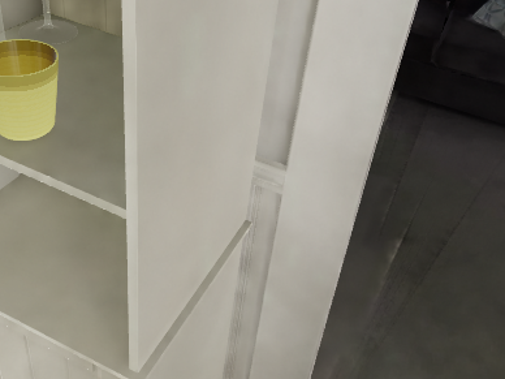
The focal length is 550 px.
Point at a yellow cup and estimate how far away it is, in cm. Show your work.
Pixel: (27, 107)
Edge pixels: (15, 39), (15, 140)
Apparent span = 140 − 39 = 101 px
Actual span ≈ 10.5 cm
Distance from the camera = focal length × actual span ÷ apparent span = 550 × 10.5 ÷ 101 = 57.2 cm
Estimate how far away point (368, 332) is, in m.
1.706
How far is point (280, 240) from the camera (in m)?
0.882
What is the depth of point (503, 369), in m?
1.666
